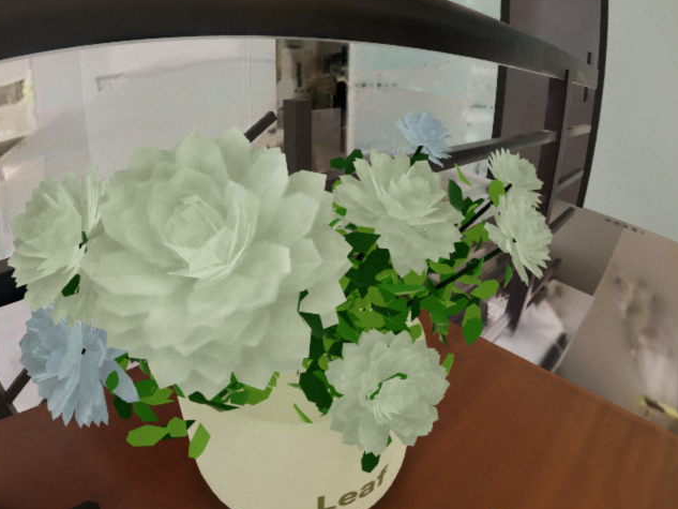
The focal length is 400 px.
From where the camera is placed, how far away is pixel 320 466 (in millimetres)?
122

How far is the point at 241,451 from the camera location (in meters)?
0.120

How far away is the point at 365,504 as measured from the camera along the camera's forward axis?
0.489 ft

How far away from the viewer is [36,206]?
8.5 centimetres

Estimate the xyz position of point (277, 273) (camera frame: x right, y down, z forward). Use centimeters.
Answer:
(-1.0, 0.3, 6.3)

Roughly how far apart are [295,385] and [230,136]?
97 mm

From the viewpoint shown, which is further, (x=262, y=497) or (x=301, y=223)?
(x=262, y=497)

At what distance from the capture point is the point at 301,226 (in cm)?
7.2

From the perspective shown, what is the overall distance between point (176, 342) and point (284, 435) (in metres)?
0.067

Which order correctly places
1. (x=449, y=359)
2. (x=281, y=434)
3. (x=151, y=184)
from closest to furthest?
1. (x=151, y=184)
2. (x=281, y=434)
3. (x=449, y=359)

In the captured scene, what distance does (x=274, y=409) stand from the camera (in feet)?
0.442

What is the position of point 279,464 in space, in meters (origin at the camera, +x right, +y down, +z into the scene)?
(-0.019, 0.070, 0.120)

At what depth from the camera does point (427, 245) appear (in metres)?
0.115

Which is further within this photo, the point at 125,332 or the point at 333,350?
the point at 333,350

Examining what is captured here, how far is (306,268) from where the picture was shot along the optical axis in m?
0.069

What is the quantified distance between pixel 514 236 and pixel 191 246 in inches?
4.14

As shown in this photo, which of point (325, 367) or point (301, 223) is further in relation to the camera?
point (325, 367)

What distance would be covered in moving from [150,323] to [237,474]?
95 millimetres

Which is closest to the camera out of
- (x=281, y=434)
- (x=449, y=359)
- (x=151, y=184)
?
(x=151, y=184)

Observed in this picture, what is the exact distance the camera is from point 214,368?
0.208ft

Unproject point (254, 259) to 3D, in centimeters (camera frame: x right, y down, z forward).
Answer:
(-1.6, 0.1, 7.3)

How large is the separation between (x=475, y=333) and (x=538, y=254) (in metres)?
0.033

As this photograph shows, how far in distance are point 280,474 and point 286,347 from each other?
0.078 metres
